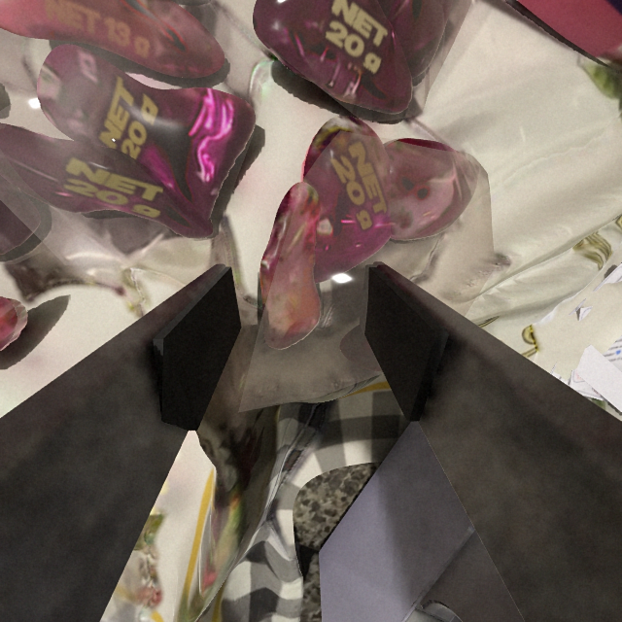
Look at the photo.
The left/right displacement of the spot at (518, 52) relative to the tool tip is 0.134 m to the right.
The separation between the fingertips and the spot at (620, 396) measures 0.243 m.
The lateral shift required before the jaws line up with the spot at (587, 21) is 0.163 m to the right.
Along the gripper's pointing direction, the spot at (587, 21) lies ahead of the fingertips by 0.087 m.
In the tool frame, the up-or-down offset from the tool line to the spot at (518, 52) is 0.115 m up.
The spot at (518, 52) lies ahead of the gripper tips, along the gripper axis, by 0.093 m.
